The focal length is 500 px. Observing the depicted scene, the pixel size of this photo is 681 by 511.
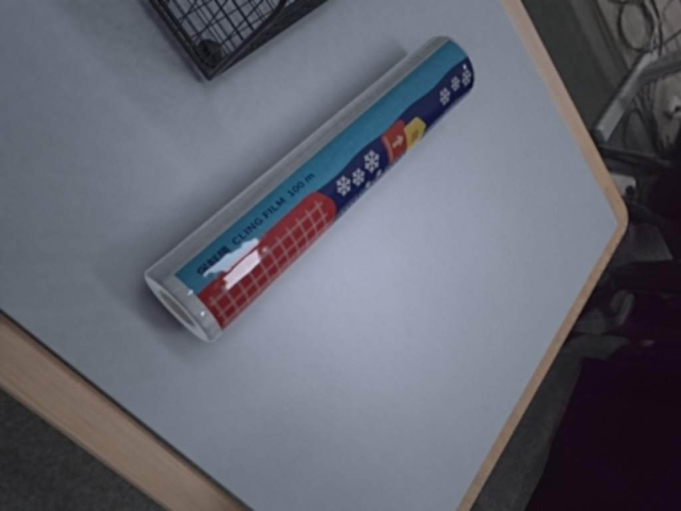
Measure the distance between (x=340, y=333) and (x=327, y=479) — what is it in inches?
4.43

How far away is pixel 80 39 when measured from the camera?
30.3 cm

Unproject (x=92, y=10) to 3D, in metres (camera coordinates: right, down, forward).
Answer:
(-0.151, -0.149, 0.307)

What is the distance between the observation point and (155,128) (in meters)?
0.33

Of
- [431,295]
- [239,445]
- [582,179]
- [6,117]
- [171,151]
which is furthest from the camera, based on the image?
[582,179]

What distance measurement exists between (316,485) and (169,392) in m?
0.14

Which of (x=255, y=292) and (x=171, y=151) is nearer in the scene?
(x=255, y=292)

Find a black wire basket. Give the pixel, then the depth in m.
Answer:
[286,20], 0.320 m

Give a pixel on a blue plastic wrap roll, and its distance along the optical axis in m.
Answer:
(431, 86), 0.379 m

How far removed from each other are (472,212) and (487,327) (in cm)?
11.2

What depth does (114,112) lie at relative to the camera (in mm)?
312

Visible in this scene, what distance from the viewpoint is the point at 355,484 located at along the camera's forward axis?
40.4cm

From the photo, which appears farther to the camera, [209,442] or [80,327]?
[209,442]

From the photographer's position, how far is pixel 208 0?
336mm

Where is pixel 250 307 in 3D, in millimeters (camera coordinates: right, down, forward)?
(-64, 37, 359)

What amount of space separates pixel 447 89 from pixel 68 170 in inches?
10.68

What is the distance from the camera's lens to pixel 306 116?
0.39 metres

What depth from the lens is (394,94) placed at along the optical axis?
0.37 metres

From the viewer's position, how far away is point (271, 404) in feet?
1.20
